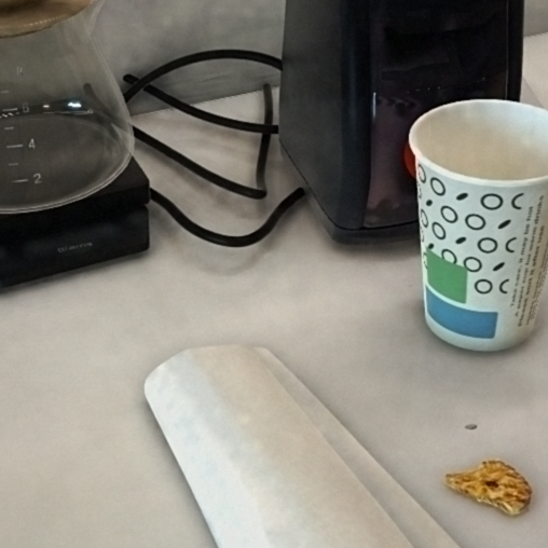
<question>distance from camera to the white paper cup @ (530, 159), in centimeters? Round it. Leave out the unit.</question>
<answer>67</answer>
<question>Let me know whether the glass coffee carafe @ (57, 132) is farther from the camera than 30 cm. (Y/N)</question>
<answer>Y</answer>
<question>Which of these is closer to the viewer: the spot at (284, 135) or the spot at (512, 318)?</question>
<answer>spot at (512, 318)</answer>
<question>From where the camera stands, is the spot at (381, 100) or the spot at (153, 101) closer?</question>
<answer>spot at (381, 100)</answer>
